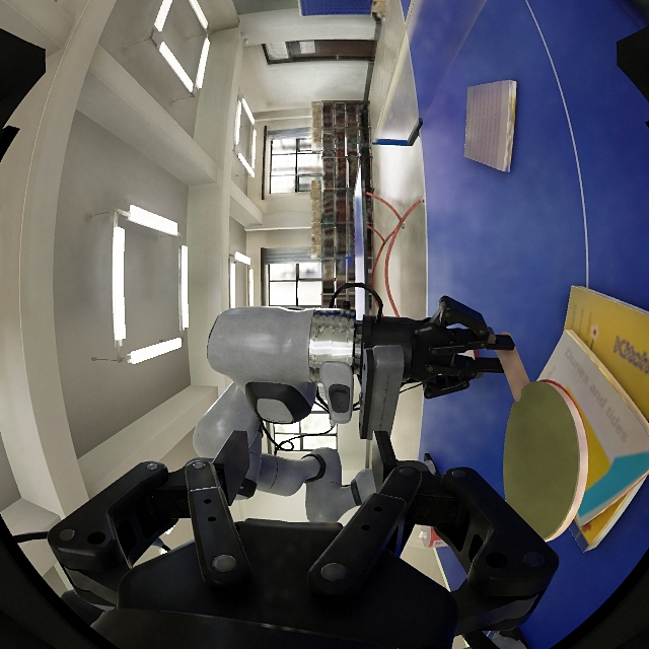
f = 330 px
How much lateral travel brings the tool tip in line with the table tennis paddle at (554, 440)? Round it.
Answer: right 20 centimeters
To get my fingers lined up with the surface at (609, 226), which way and how far do I move sideways? Round it.
Answer: right 32 centimeters
In this image, how far are the gripper's fingertips from the surface at (648, 158)? Round it.
Answer: 39 centimeters
